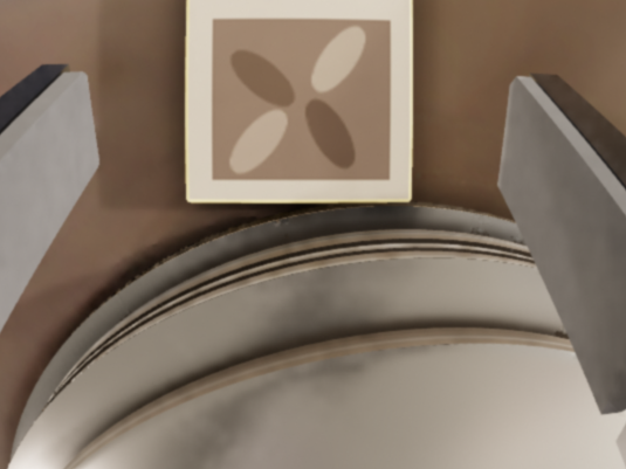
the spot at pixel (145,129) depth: 16.6 centimetres
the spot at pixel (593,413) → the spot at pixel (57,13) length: 18.5 centimetres
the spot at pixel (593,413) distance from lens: 13.9 centimetres
